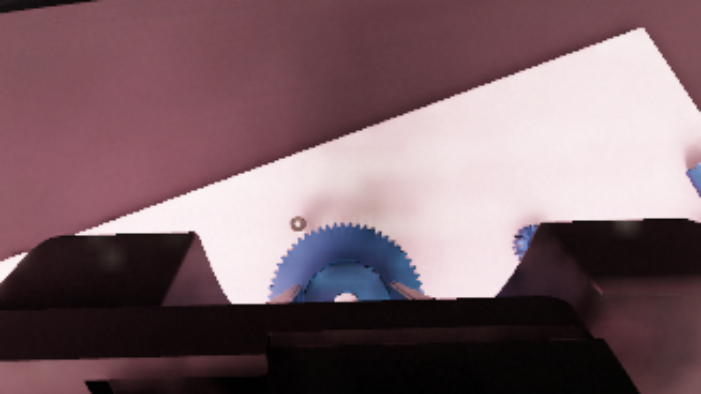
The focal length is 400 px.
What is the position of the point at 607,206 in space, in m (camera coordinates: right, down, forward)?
(0.134, 0.001, 0.222)

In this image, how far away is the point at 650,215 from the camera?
22.3 cm

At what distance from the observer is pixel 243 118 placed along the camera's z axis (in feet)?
0.734

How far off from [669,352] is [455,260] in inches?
6.57

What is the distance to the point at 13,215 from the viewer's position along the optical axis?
21.0 cm

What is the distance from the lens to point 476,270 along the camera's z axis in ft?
0.704

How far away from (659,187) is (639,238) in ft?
0.726

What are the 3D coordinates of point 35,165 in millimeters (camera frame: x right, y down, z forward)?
(-180, -20, 214)

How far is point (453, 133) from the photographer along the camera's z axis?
22.3 centimetres

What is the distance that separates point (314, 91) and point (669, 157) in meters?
0.199

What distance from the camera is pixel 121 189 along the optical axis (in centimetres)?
21.5

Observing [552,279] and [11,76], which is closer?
[552,279]

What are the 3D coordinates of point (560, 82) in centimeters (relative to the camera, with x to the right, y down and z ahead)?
(11.9, -6.9, 23.0)

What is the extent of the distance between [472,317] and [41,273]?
0.044m

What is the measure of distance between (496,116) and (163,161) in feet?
0.621

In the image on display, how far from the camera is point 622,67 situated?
0.765 ft

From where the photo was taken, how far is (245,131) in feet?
0.731

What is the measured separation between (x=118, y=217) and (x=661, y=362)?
0.230 meters

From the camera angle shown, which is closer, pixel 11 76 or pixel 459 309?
pixel 459 309

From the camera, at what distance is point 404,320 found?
0.122ft
